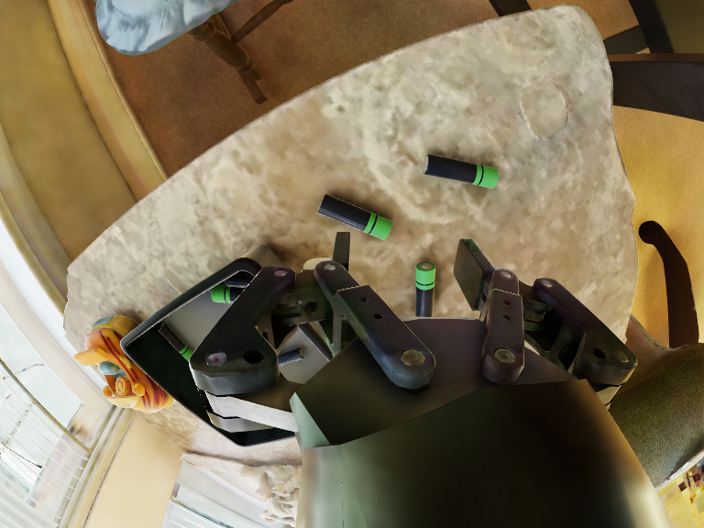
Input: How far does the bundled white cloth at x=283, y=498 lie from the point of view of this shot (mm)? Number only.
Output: 358
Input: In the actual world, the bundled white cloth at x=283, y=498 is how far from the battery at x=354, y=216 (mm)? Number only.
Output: 396
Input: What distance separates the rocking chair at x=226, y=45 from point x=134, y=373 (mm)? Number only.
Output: 466
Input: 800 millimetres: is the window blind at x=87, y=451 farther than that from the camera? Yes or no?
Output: no
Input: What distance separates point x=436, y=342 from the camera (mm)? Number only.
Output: 90
